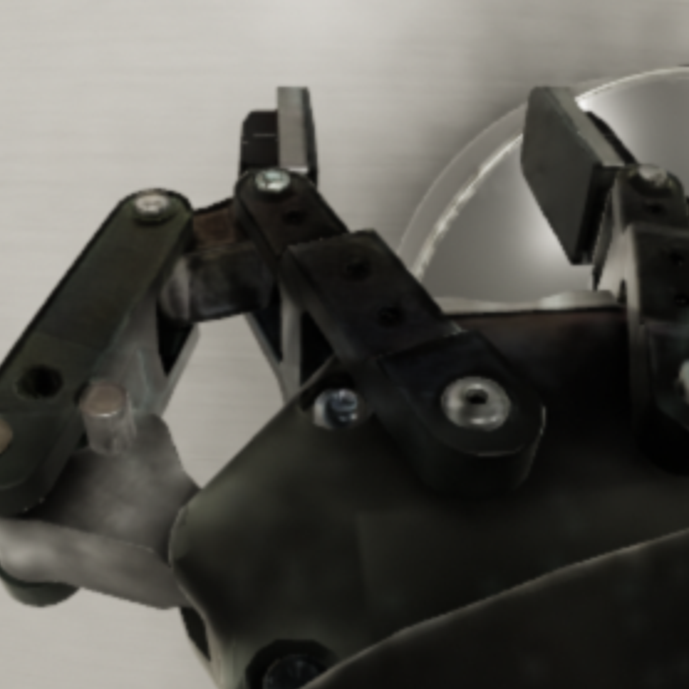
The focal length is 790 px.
Depth of the surface at (206,529) from the viewer in inches? Format: JSON
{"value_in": 2.9}
Tell me how far it is between the surface at (375,209) and the surface at (63,97). [inches] Format: JSON
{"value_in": 6.6}
Work out how far the surface at (596,573) is from the camera's viewpoint. [inches] Format: JSON
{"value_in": 1.8}
How far away does the surface at (179,410) sit from the point where this was shot in inches? Format: JSON
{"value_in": 16.4}
Distance, the surface at (179,410) to the surface at (206,529) in inches? Format: JSON
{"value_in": 13.8}
